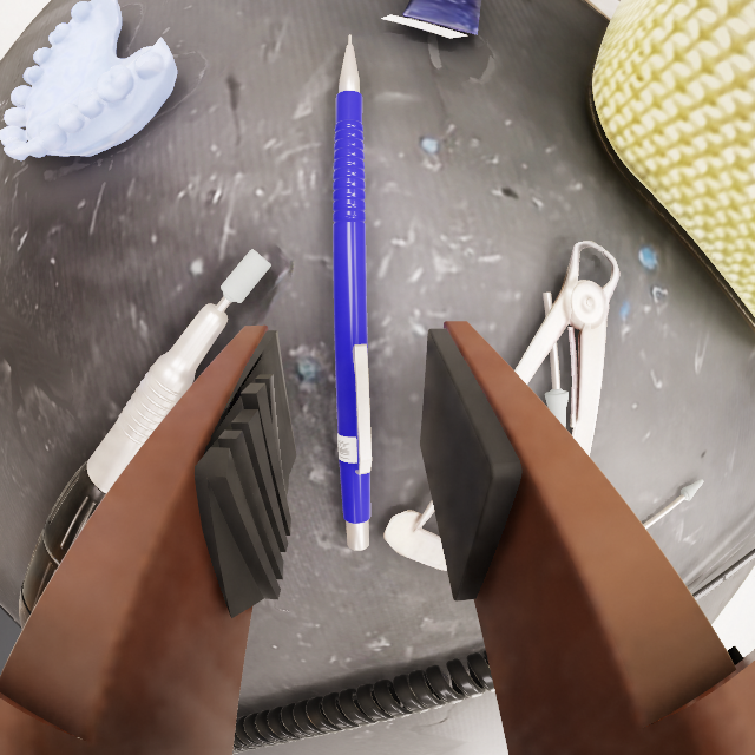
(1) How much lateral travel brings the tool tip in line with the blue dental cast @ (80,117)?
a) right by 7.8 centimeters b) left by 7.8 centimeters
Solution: b
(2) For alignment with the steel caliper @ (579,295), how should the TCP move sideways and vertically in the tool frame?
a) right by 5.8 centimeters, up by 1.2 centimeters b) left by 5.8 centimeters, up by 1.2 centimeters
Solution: a
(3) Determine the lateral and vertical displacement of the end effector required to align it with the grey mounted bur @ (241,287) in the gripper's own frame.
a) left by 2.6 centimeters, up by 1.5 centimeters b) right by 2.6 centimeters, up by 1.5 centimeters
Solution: a
